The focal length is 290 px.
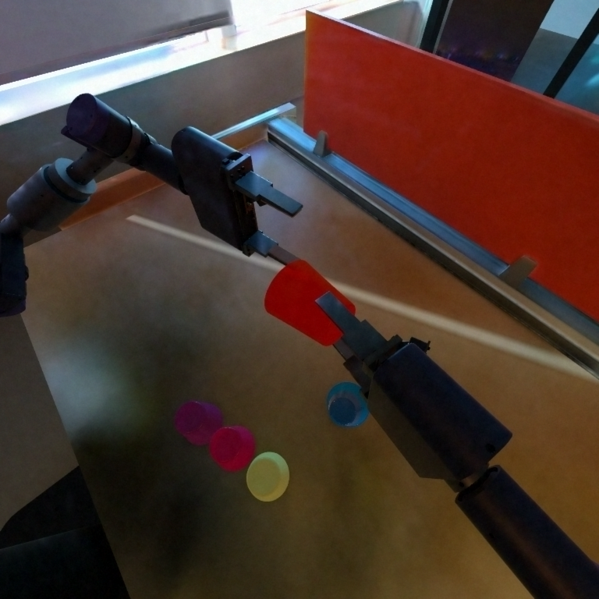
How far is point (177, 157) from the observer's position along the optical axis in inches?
14.00

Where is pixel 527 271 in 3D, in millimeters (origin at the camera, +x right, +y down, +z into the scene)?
(531, -64, 664)

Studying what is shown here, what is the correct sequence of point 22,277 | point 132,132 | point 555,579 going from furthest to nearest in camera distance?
point 22,277 > point 132,132 > point 555,579

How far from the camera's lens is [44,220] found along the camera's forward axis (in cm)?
47.5

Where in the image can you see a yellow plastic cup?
[260,476]

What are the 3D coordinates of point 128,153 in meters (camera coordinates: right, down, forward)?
(-0.252, -0.216, 0.421)

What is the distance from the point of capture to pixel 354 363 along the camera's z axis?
1.081ft

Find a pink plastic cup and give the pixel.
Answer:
(225, 451)

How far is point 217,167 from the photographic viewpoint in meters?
0.327

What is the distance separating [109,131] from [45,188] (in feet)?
0.502

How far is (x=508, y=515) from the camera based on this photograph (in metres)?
0.199

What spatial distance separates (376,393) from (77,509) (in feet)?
3.202

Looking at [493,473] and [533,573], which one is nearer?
[533,573]

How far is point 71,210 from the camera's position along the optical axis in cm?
48.0

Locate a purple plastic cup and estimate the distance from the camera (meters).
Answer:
(206, 416), 0.515 meters

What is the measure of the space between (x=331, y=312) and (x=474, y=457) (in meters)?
0.157

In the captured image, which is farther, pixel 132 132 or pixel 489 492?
pixel 132 132

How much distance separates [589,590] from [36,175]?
2.432 ft

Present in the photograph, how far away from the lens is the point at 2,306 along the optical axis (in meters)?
0.489

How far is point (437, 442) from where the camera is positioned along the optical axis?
18.6cm
